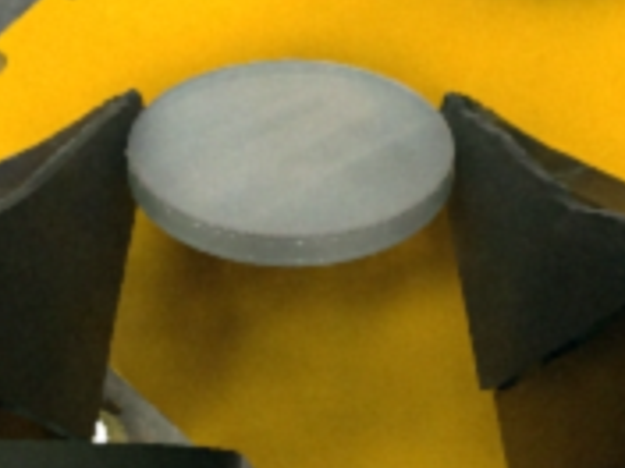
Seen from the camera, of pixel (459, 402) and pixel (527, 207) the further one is pixel (459, 402).
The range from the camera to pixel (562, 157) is 105 mm.
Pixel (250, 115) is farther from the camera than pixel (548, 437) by 34 mm.
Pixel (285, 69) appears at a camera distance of 158 mm.
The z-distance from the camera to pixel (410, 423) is 152 mm.
